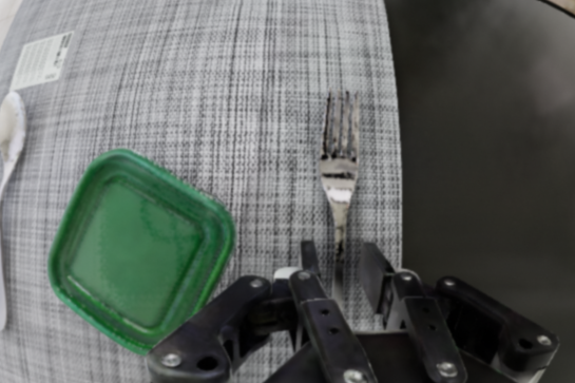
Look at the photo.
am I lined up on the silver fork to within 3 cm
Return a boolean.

False

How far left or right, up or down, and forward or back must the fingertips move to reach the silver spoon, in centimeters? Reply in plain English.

23.2 cm left, 9.4 cm up and 3.6 cm forward, relative to the hand.

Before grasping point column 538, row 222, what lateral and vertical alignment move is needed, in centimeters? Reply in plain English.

It needs 16.0 cm right and 1.2 cm up.

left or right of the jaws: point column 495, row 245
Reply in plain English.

Right, as far as I can tell.

